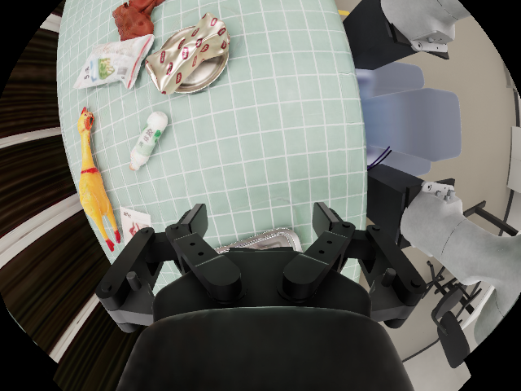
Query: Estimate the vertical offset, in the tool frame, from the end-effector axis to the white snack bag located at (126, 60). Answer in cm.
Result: up by 22.3 cm
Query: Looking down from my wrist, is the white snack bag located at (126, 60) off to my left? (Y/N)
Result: Y
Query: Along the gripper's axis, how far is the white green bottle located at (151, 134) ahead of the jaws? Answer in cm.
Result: 16.3 cm
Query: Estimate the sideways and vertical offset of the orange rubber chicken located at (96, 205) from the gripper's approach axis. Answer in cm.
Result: left by 33.7 cm, down by 5.4 cm
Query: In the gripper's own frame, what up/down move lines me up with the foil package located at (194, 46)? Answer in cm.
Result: up by 20.0 cm
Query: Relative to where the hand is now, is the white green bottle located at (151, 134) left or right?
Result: left
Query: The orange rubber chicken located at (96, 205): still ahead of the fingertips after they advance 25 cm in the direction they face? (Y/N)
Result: N
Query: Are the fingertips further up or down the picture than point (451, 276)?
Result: up
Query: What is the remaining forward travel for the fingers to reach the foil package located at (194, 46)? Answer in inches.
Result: 5.0 in
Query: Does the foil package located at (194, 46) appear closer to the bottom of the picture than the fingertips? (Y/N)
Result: N
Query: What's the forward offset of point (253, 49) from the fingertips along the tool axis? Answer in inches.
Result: 7.6 in
